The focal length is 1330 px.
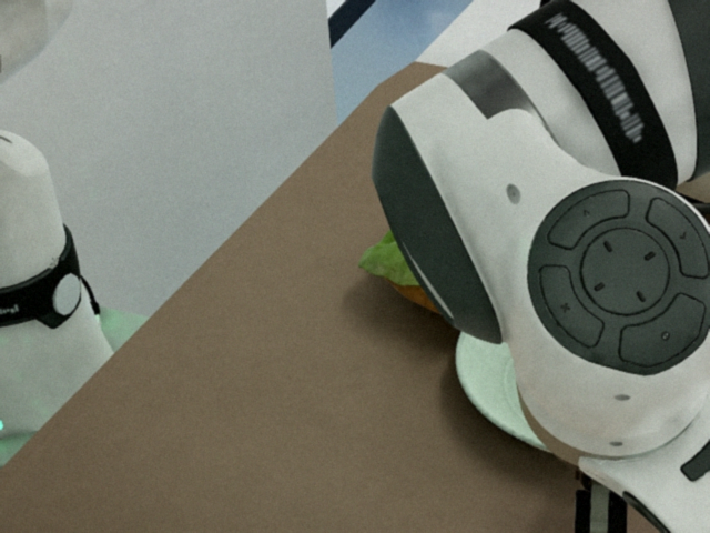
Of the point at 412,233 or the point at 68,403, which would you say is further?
the point at 68,403

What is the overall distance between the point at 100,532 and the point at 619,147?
467mm

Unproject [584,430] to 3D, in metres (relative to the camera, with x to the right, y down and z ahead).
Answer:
(0.094, 0.067, 0.544)

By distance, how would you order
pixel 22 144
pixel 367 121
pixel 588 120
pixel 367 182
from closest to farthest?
1. pixel 588 120
2. pixel 22 144
3. pixel 367 182
4. pixel 367 121

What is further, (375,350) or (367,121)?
(367,121)

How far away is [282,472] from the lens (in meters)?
0.88

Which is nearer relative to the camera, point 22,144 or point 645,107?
point 645,107

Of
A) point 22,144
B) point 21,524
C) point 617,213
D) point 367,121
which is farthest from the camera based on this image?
point 367,121

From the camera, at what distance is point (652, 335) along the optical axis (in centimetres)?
47.4

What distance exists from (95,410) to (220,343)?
0.350ft

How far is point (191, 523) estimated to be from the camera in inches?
33.48

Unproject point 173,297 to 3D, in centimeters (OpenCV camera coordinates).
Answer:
(-14.3, 2.4, 104.6)

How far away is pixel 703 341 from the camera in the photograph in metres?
0.48

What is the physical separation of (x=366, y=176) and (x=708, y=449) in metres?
0.61

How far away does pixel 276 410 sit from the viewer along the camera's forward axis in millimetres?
931

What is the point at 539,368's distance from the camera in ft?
1.66

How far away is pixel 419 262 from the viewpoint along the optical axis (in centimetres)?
54.6

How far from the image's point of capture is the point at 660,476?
59.5 cm

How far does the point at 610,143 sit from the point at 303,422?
43.8cm

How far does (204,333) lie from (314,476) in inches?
7.06

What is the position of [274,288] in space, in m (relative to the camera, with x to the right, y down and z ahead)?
(-0.063, 0.017, 1.046)

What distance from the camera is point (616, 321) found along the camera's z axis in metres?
0.47

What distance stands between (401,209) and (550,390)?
0.10 metres
